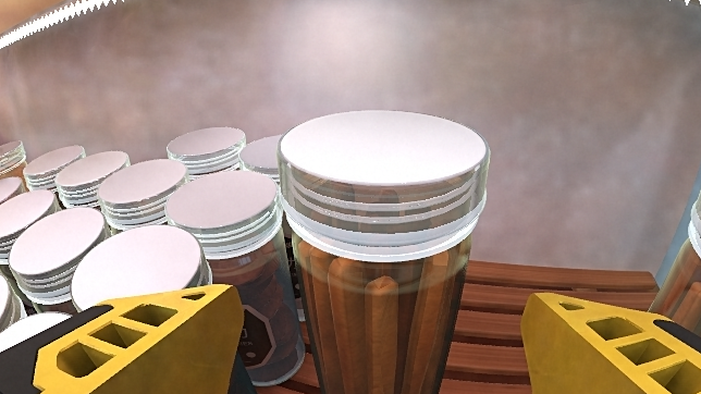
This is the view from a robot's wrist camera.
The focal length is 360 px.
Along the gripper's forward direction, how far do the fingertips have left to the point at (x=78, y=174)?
10.5 cm forward.
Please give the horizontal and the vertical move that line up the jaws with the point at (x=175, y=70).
25.9 cm to the left and 2.9 cm up to line up with the point at (x=175, y=70).
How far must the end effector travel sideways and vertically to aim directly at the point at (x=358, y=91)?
Move 2.9 cm to the left and 0.1 cm up to align with the point at (x=358, y=91).
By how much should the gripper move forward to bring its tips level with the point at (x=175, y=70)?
Looks like 31.7 cm.
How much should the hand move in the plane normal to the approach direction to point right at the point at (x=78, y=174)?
In the gripper frame, pointing the fingers straight at the point at (x=78, y=174) calls for a shift of 22.6 cm to the left and 1.2 cm down.
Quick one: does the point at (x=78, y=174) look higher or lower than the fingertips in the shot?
The point at (x=78, y=174) is higher in the shot.
